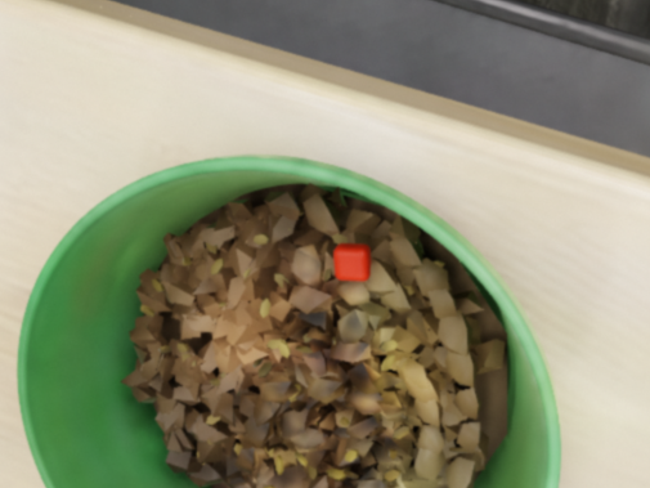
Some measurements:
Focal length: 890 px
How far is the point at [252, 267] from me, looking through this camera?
20.7 centimeters
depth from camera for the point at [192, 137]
23.0 centimeters
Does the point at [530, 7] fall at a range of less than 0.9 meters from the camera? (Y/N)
N
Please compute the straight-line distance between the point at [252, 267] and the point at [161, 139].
4.9 centimeters
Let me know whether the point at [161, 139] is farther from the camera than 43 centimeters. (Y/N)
N
